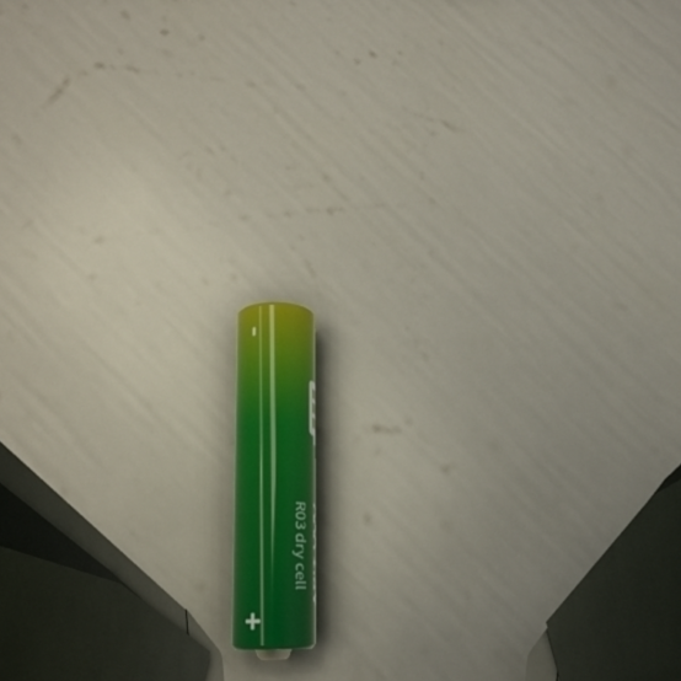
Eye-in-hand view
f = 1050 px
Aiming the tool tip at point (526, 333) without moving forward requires 2.2cm to the right and 0.9cm up.
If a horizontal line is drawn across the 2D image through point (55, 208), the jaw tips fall below it.
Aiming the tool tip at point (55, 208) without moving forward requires 4.4cm to the left and 2.5cm up.
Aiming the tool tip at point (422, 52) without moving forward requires 0.8cm to the right and 4.6cm up.
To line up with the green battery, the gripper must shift left.
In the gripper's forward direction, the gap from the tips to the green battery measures 3.2cm.
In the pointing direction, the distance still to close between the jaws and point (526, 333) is 5.9cm.
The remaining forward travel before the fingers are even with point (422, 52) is 8.2cm.
